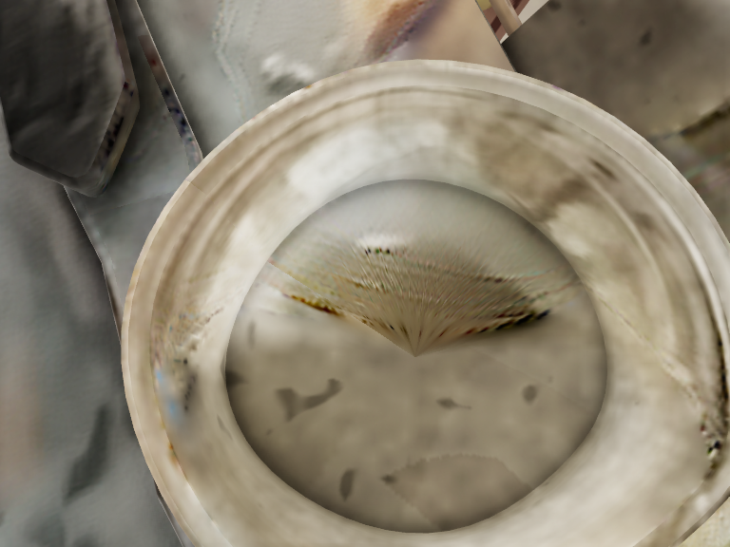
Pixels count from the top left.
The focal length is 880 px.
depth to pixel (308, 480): 8.1 in
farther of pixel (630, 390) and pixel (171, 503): pixel (630, 390)
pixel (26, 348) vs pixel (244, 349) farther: pixel (26, 348)
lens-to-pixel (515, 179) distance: 7.6 in
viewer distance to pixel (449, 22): 10.6 in
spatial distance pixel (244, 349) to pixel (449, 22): 5.0 in
